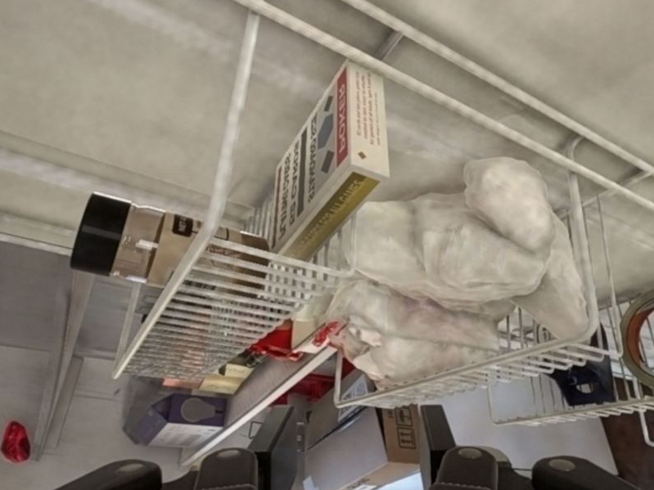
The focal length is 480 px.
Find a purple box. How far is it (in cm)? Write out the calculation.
Pixel: (163, 421)
Edges: (140, 418), (224, 422)
Size in the image = √((224 - 140)² + (422 - 418)²) = 84 px
Physical size ≈ 20.9 cm
Distance = focal length × physical size / size in the image = 480 × 20.9 / 84 = 119.4 cm
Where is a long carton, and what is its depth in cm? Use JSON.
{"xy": [302, 224], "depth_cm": 21.6}
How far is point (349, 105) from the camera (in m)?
0.20
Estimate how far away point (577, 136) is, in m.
0.29
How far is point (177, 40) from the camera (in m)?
0.24
